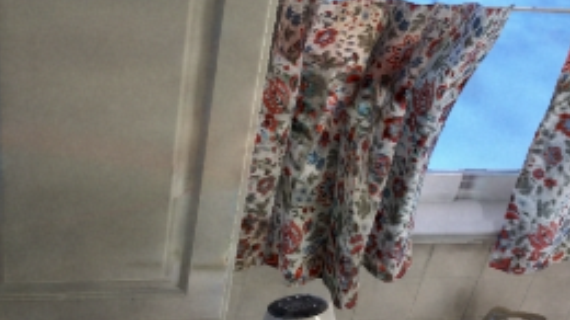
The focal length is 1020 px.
**Question:** Farther one, the spot at (172, 58) or the spot at (417, 18)?
**Answer:** the spot at (417, 18)

**Question:** Is the spot at (165, 275) nearer the camera than the spot at (264, 255), or is it the reverse?
**Answer:** the spot at (165, 275)

**Question:** How far back from the lens is the spot at (360, 69)?
**Answer:** approximately 1.49 m

**Question:** What's the camera's distance to the spot at (42, 158)?
**Answer:** approximately 1.12 m

**Question:** distance from camera to the spot at (413, 200)?
**Answer:** approximately 1.61 m

**Question:** What is the true 3D distance from the spot at (264, 255) to the spot at (172, 58)?
**Answer:** approximately 0.67 m

